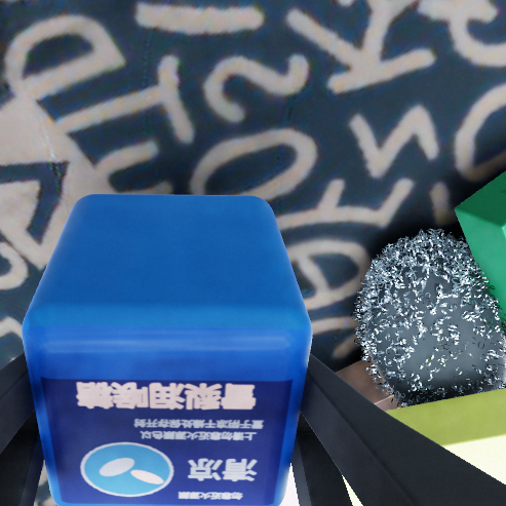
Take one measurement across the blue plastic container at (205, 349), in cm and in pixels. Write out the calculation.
Real size ≈ 4.9 cm
Opposite edges: (24, 349), (309, 349)
Size in the image = 309 - 24 = 285 px
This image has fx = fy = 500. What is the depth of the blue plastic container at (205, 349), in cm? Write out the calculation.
Distance = focal length × real size / size in the image = 500 × 4.9 / 285 = 8.6 cm
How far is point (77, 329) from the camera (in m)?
0.085
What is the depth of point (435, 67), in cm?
15.1
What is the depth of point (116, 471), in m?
0.100
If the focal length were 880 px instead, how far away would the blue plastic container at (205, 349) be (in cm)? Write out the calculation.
Distance = focal length × real size / size in the image = 880 × 4.9 / 285 = 15.1 cm
